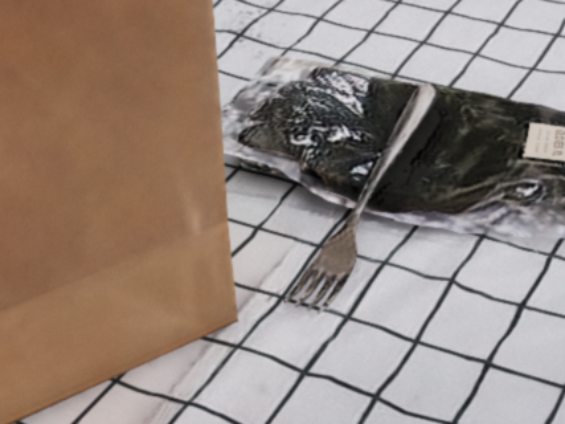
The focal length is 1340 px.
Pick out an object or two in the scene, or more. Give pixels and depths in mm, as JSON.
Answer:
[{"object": "silver utensil", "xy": [428, 96], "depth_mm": 789}]

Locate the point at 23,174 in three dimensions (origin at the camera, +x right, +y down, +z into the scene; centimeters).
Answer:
(-11.0, -1.6, 56.0)

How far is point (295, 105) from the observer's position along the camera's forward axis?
80.6 cm

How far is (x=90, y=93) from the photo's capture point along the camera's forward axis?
22.24 inches

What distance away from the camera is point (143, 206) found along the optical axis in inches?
24.15

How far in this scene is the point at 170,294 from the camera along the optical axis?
0.645 meters

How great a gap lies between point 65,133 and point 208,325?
5.78 inches

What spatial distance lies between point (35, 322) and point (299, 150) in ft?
0.726

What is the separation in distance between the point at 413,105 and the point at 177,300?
0.211 m

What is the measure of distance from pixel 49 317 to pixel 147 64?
126 mm

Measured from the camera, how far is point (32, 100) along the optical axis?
54.5 centimetres

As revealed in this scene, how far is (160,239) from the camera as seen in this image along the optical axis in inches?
24.76

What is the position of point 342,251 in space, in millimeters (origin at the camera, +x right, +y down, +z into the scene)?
(32, 21, 715)

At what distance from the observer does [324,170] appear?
750 mm

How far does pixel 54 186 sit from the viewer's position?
57.5 centimetres
